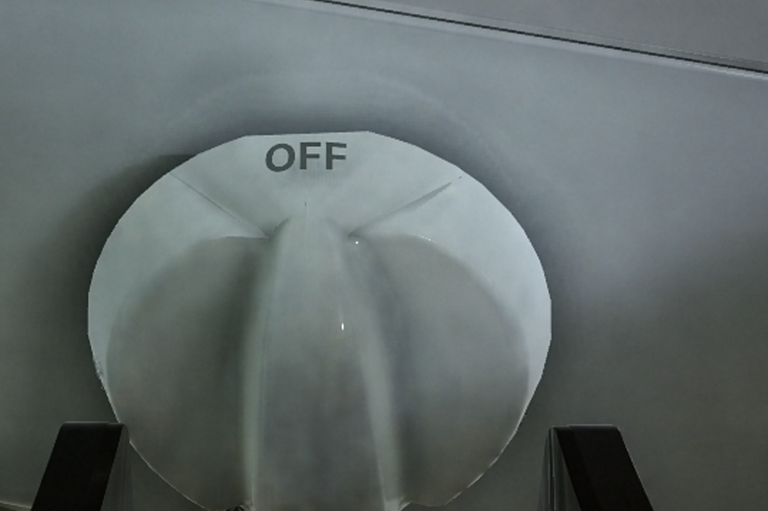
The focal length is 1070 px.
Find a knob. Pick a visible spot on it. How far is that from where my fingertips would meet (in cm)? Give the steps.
Where the fingertips would meet: pixel (337, 475), depth ≈ 11.8 cm
Knob: pixel (321, 313), depth ≈ 11.6 cm
Ahead = object depth − fingertip depth = 11.6 − 11.8 = -0.2 cm
Right of the fingertips ≈ -0.2 cm
Down from the fingertips ≈ -1.8 cm
Total distance = √(ahead² + right² + down²) = √((-0.2)² + (-0.2)² + (-1.8)²) = 1.8 cm
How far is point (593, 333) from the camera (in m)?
0.153
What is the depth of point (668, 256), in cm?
14.8
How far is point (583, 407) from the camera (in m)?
0.158
